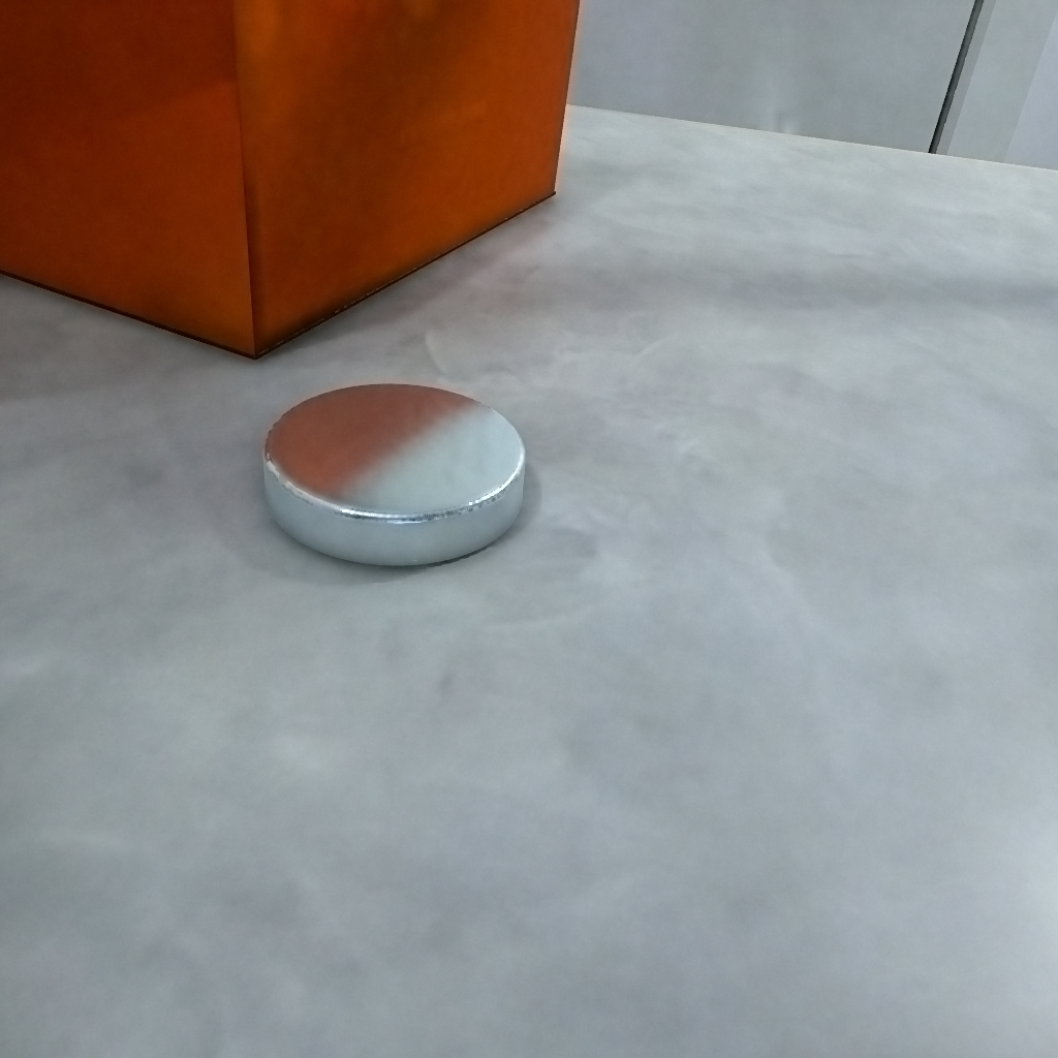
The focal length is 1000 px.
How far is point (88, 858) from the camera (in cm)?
16.0
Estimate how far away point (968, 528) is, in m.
0.26
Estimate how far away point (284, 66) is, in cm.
26.8
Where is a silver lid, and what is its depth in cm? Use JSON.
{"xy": [414, 463], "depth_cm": 23.6}
